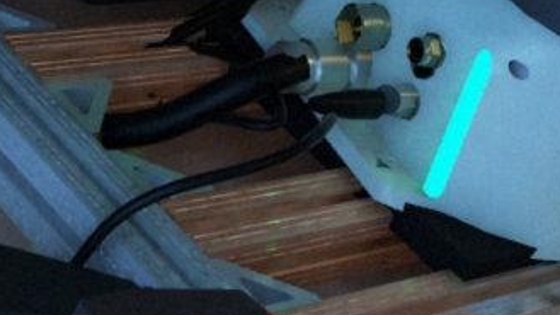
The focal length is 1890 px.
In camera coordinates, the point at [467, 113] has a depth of 34 in.
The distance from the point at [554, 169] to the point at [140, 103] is 8 in.
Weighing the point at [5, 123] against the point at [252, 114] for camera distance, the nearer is the point at [5, 123].
